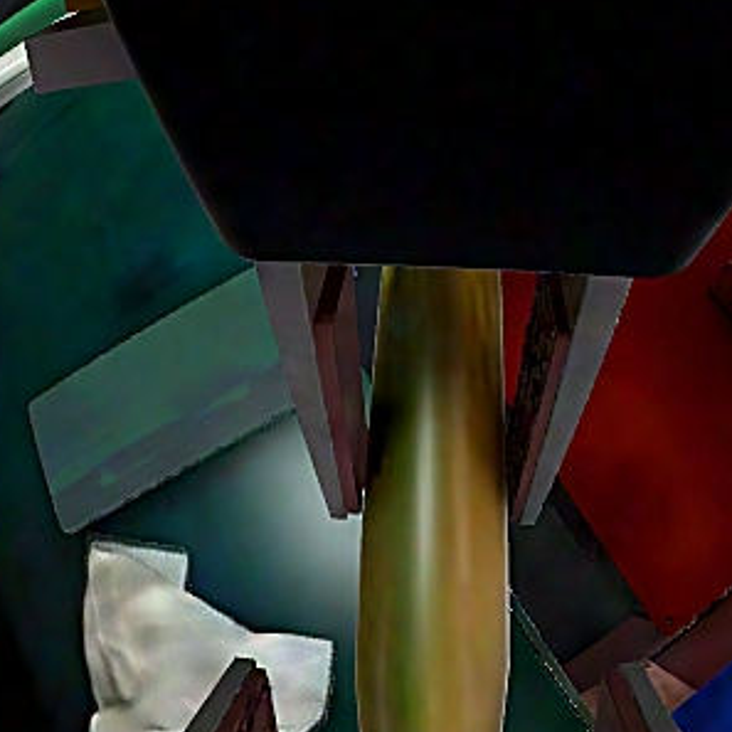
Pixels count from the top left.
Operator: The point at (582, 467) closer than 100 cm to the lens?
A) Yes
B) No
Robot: A
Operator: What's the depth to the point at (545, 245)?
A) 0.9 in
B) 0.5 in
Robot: A
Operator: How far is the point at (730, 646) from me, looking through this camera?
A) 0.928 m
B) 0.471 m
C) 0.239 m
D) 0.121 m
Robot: B
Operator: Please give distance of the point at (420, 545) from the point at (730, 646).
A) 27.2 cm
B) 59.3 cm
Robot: B
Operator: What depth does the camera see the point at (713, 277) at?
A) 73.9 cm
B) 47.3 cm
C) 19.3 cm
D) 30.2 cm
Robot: A
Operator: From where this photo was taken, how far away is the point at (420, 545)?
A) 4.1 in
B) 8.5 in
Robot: A
